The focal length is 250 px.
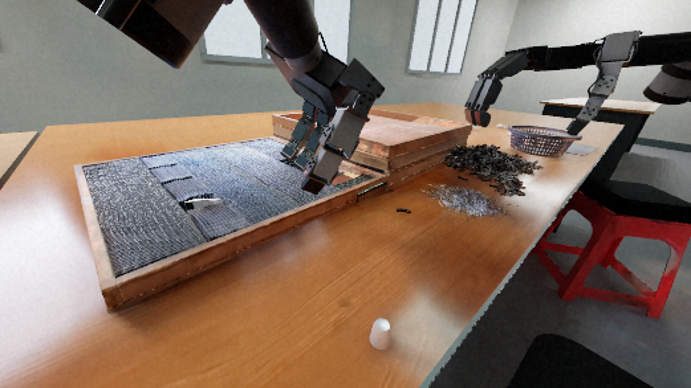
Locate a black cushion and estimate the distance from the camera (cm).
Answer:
(613,196), 116.6 cm

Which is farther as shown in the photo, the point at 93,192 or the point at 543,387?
the point at 543,387

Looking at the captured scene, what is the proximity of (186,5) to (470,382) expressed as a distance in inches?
47.26

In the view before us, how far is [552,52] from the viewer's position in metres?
0.454

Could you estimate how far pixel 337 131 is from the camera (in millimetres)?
300

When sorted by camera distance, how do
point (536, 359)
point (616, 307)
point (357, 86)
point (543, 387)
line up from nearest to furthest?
point (357, 86)
point (543, 387)
point (536, 359)
point (616, 307)

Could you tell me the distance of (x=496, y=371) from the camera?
95.8 centimetres

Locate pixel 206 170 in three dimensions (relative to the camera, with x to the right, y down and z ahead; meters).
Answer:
(-0.262, -0.045, 0.456)

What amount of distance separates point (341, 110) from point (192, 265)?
235 mm

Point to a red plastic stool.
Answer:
(608,235)

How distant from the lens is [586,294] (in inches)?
50.09

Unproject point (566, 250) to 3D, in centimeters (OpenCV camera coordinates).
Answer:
(130.1, 33.4, 158.7)

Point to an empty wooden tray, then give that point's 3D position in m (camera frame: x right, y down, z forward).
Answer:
[397, 133], at (0.127, -0.159, 0.660)

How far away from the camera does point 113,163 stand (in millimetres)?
455

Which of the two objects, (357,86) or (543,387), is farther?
(543,387)

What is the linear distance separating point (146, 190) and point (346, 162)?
35.4 centimetres

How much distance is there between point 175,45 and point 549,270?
5.937 feet

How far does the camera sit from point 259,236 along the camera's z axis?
30.4cm

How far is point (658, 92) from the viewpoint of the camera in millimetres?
529

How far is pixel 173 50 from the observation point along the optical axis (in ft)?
0.418
